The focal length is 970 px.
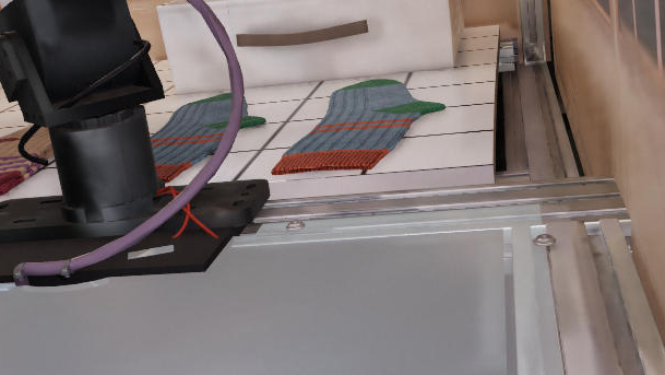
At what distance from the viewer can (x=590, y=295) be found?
450 millimetres

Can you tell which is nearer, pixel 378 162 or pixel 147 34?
pixel 378 162

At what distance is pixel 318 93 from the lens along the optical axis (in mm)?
1016

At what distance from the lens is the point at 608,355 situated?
0.392 metres

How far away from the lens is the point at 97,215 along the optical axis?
611 millimetres

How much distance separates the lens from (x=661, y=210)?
421 mm

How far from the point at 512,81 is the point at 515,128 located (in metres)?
0.254

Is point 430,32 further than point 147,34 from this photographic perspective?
No

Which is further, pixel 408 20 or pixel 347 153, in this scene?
pixel 408 20

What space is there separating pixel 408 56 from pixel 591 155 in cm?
31.0

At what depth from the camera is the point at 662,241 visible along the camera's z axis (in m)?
0.425

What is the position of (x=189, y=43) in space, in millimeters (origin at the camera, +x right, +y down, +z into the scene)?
(-161, -162, 1087)

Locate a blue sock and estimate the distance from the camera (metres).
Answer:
[351,139], 0.776 metres

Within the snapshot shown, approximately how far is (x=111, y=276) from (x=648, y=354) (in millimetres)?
300

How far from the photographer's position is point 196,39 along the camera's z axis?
1.084 metres

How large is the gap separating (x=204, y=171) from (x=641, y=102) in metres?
0.238

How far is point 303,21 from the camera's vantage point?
3.467 feet

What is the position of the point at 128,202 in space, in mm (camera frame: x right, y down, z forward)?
(-129, 10, 610)
